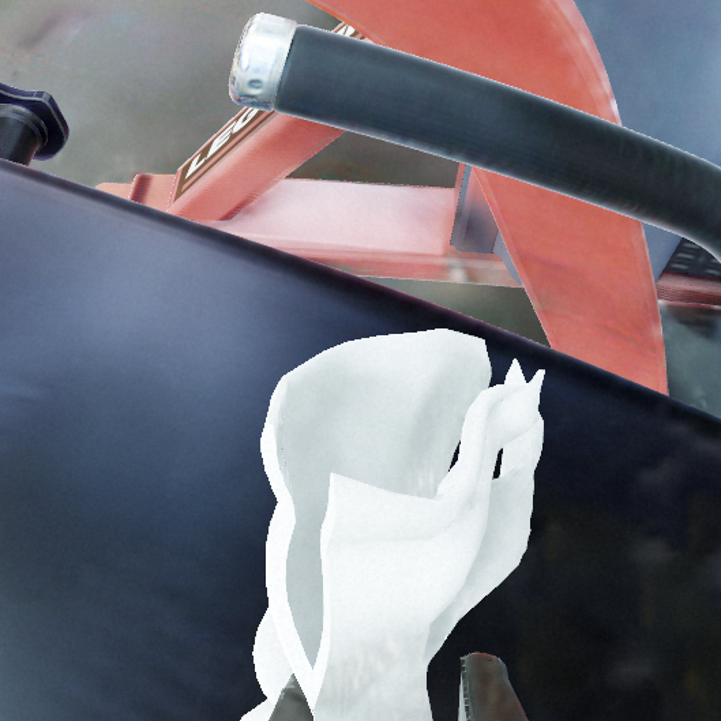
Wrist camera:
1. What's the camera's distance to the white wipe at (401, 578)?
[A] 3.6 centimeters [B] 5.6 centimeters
[B] 5.6 centimeters
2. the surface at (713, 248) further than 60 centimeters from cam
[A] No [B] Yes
[A] No
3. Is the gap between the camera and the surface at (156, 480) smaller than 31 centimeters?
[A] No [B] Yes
[B] Yes
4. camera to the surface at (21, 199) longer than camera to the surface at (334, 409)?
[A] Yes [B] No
[A] Yes
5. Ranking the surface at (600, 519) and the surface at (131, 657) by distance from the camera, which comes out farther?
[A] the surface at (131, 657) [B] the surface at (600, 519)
[B] the surface at (600, 519)
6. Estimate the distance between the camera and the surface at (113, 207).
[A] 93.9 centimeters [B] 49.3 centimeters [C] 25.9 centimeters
[C] 25.9 centimeters
